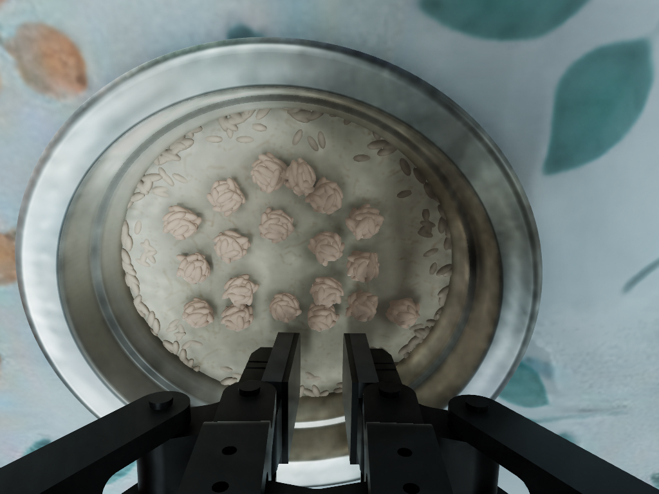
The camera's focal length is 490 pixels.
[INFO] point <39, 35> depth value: 5.3 inches.
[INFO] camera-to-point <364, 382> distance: 4.7 inches.
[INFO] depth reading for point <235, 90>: 4.2 inches.
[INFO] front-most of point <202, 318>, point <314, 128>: Point <314, 128>.
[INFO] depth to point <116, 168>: 4.9 inches.
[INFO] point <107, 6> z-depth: 5.2 inches.
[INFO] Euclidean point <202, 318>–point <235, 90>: 2.9 inches.
